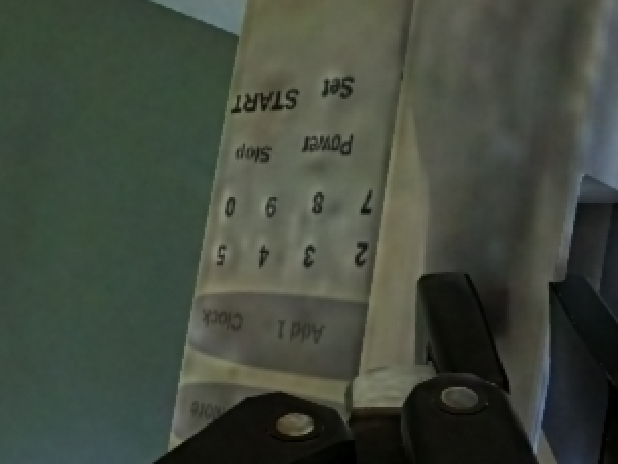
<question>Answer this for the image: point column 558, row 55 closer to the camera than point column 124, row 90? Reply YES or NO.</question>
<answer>YES.</answer>
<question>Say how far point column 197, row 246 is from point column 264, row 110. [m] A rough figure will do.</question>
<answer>~0.18 m.</answer>
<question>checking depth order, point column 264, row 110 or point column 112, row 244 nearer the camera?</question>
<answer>Point column 264, row 110.</answer>
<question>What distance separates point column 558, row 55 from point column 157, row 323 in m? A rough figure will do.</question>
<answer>~0.29 m.</answer>
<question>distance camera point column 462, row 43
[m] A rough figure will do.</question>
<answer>~0.19 m.</answer>
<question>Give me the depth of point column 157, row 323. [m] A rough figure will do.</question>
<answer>~0.44 m.</answer>
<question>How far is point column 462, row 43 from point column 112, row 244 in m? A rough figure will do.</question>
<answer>~0.26 m.</answer>
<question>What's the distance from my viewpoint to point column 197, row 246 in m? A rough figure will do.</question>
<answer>~0.45 m.</answer>
